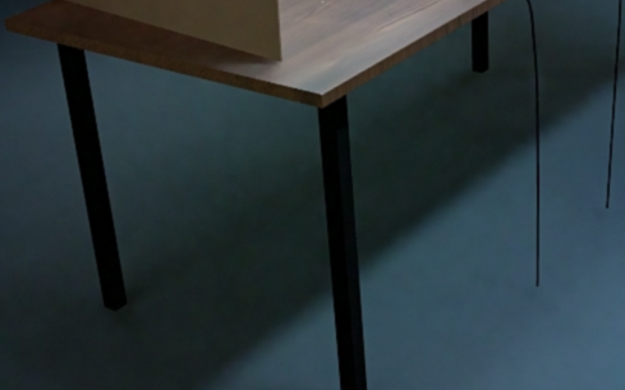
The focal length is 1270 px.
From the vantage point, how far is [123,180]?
3600 millimetres

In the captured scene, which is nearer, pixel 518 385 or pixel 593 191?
pixel 518 385

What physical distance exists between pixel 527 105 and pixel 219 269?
4.001 feet

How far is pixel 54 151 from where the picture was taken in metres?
3.81

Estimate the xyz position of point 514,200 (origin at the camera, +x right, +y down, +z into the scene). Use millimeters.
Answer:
(527, 13, 3323)

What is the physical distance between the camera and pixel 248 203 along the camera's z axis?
3.42 metres

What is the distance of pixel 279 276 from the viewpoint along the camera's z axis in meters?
3.07

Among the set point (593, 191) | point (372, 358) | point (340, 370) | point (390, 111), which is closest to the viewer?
point (340, 370)

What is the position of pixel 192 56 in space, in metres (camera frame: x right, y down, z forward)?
(-0.223, -0.256, 2.362)

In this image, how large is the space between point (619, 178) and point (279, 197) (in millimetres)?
908

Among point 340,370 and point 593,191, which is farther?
point 593,191

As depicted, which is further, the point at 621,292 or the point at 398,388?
the point at 621,292

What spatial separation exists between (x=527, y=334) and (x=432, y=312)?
22.6 centimetres

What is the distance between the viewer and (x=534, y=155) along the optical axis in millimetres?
3544

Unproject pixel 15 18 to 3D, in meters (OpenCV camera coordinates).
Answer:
(-0.612, -0.364, 2.634)

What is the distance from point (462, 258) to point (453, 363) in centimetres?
43.4

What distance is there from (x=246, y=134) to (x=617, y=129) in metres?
1.09

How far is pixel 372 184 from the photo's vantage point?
11.359 feet

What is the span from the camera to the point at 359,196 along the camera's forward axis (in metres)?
3.41

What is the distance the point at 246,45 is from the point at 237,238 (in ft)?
3.22

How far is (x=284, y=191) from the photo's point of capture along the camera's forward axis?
11.380 feet

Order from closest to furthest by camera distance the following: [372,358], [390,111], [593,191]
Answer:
[372,358], [593,191], [390,111]

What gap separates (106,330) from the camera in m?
2.92
